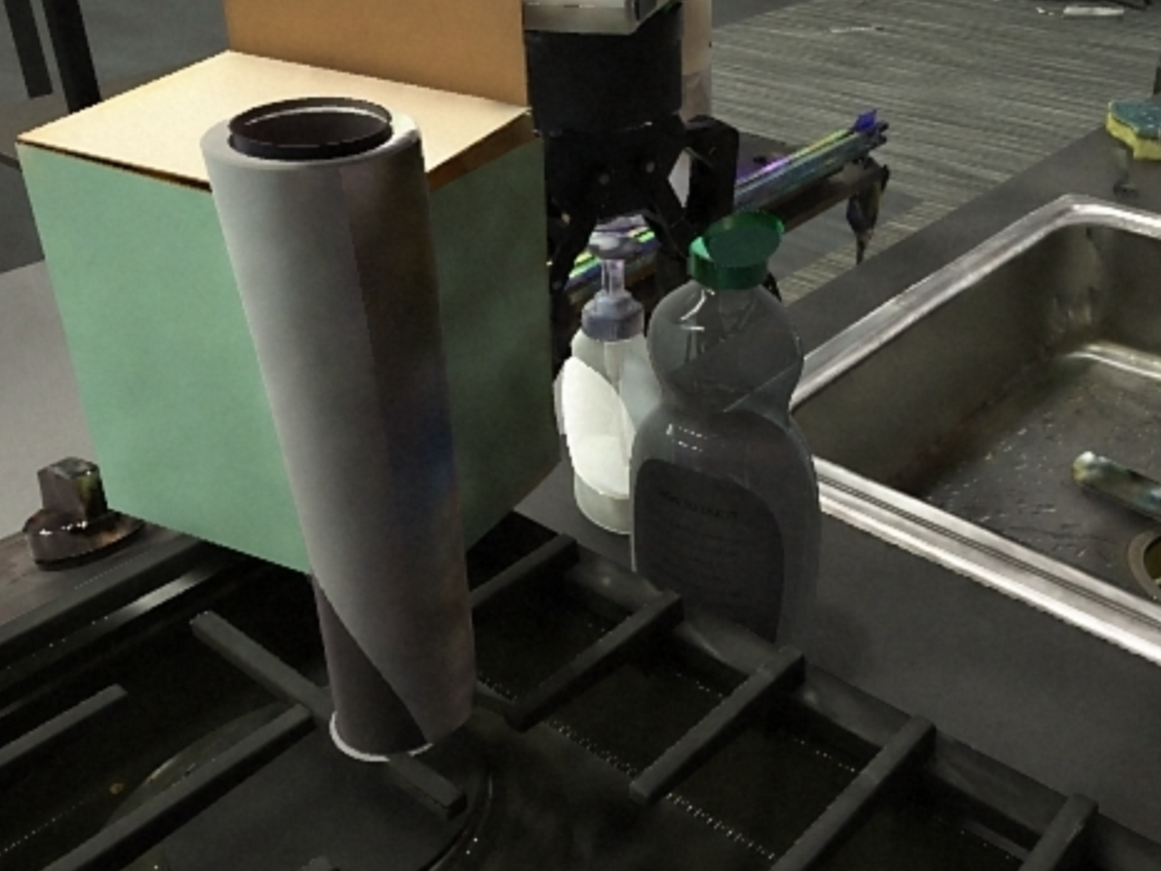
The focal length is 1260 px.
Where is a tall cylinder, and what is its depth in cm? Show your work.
Position in the image: (395, 507)
Endpoints: (301, 97), (443, 738)
Apparent size = √((443 − 301)² + (738 − 97)²) = 657 px
True size ≈ 20.9 cm
Depth = focal length × true size ÷ apparent size = 1260 × 20.9 ÷ 657 = 40.1 cm
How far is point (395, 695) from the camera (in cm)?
40.3
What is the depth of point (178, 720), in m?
0.519
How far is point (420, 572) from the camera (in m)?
0.382
